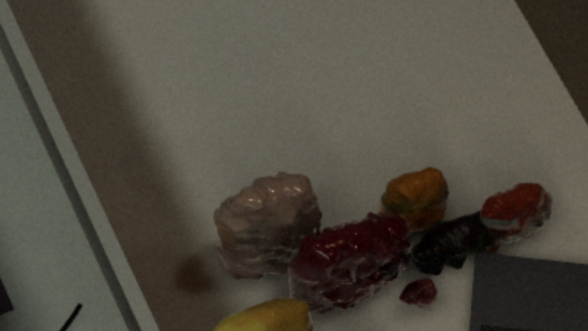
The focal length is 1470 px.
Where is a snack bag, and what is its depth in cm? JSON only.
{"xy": [258, 217], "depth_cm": 184.0}
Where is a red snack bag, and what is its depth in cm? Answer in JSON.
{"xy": [322, 273], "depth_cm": 185.0}
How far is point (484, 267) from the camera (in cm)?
203.2
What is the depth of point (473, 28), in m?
2.18
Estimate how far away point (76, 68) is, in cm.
210.1
